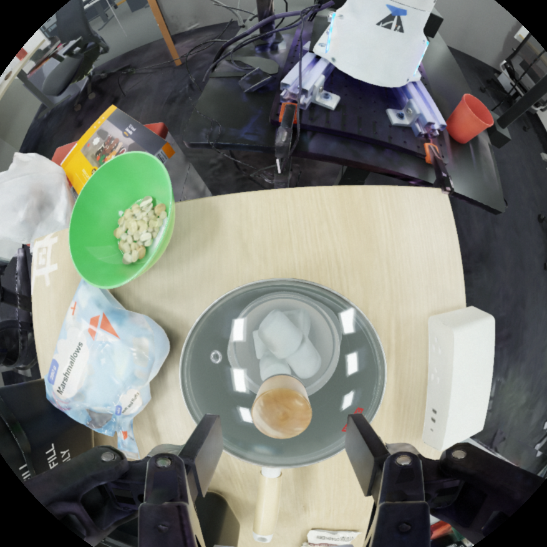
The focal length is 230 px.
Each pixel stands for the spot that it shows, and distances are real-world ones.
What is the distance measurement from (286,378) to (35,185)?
69.2 centimetres

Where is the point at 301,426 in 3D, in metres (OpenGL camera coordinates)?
(0.016, -0.091, -0.118)

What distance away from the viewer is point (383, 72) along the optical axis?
0.216 metres

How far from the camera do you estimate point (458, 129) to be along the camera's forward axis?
0.879 ft

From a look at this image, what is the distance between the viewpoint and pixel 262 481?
16.6cm

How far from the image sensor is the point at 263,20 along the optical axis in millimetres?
248

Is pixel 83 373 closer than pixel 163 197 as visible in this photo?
Yes

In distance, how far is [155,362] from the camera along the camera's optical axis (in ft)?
0.697

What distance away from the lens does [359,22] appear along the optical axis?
6.15 inches

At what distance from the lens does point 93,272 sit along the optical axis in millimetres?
218

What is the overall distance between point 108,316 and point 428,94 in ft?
1.847

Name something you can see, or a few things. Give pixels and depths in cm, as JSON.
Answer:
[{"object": "thick cable", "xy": [217, 55], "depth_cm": 32.5}, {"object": "glass pot lid", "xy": [306, 386], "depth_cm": 14.9}, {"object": "green bowl", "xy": [99, 216], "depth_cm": 24.6}, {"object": "white power socket box", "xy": [452, 403], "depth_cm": 18.1}]

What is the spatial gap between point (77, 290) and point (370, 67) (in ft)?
1.599

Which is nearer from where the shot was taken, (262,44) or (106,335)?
(106,335)

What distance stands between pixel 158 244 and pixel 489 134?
68.1 centimetres

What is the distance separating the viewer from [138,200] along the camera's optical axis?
0.272 m

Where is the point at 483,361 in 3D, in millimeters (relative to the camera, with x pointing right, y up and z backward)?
(244, -107, -182)
